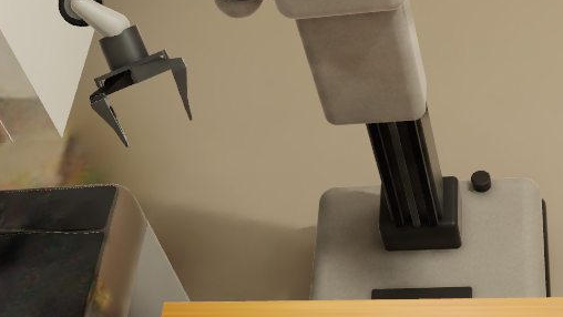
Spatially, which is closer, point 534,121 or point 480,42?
point 534,121

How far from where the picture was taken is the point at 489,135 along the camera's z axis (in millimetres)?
2864

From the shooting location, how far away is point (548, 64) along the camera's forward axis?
9.716 ft

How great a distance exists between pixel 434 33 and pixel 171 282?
4.397ft

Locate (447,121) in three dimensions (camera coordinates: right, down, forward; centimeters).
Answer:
(40.4, -9.1, 292.1)

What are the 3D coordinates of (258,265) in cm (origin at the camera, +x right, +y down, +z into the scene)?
(-5.3, 24.9, 277.8)

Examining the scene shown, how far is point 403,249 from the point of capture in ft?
8.08

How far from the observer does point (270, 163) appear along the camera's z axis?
296.5cm

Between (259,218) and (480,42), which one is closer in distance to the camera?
(259,218)

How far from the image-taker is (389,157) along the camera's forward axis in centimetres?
225.4

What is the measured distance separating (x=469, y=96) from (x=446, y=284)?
27.57 inches

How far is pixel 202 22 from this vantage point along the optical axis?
3.35m

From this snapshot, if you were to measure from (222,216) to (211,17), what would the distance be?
0.72 metres

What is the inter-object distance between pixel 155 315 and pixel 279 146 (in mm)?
1091

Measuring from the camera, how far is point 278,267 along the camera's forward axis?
2762 millimetres

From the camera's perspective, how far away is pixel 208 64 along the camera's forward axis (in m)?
3.24

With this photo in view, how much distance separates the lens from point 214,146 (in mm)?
3043

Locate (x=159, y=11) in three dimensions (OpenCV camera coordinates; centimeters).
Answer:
(-35.6, -42.7, 342.3)

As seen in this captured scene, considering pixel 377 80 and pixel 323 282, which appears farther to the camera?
pixel 323 282

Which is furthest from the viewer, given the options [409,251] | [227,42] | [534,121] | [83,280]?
[227,42]

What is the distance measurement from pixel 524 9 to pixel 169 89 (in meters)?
0.96

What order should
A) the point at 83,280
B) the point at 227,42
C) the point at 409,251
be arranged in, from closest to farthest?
the point at 83,280 → the point at 409,251 → the point at 227,42

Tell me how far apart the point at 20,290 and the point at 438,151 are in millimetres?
1355
